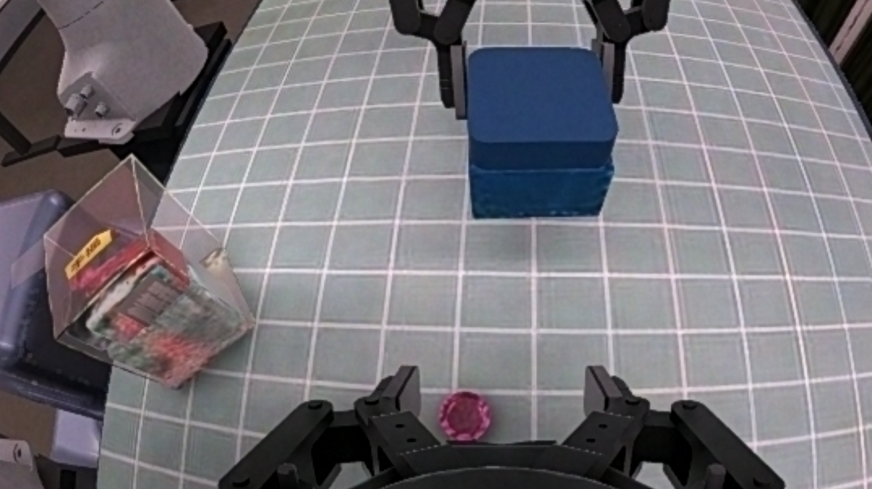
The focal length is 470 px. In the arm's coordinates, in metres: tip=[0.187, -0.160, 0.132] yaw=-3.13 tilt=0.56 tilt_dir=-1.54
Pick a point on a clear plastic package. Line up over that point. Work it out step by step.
Clear plastic package: at (148, 303)
Where the gripper would land: (504, 411)
Gap right in the image ~ -0.195 m
Gap up in the image ~ 0.034 m
Image right, in the arm's axes = (cos(yaw), sin(yaw)) = (cos(-3.13), sin(-3.13)) = (-1.000, -0.012)
Image up, in the arm's axes = (-sin(yaw), cos(yaw)) = (0.012, -1.000)
Move = gap right * image right + gap up * image up = -0.195 * (-1.000, -0.012) + 0.034 * (0.012, -1.000) = (0.195, -0.032) m
Goal = tip + move = (0.187, -0.160) + (0.195, -0.032) = (0.382, -0.192) m
Length of the move = sqrt(0.195**2 + (-0.032)**2) = 0.198 m
Already lined up (within 0.02 m)? 0.198 >= 0.02, so no
